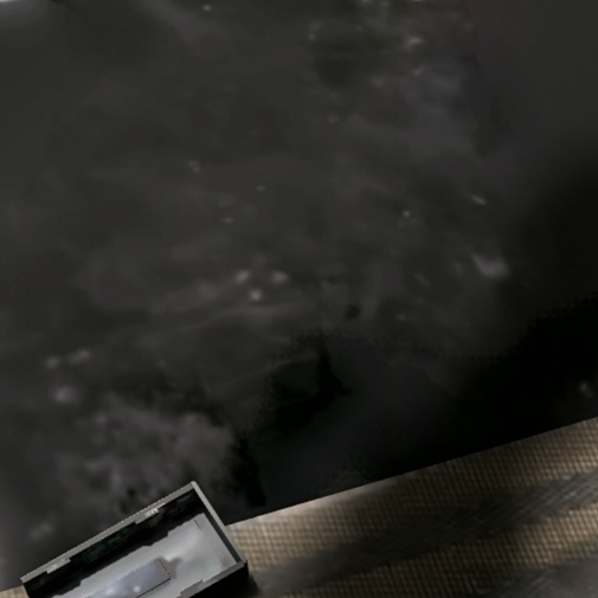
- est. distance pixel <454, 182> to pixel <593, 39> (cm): 8
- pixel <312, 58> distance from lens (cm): 82
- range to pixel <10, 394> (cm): 76
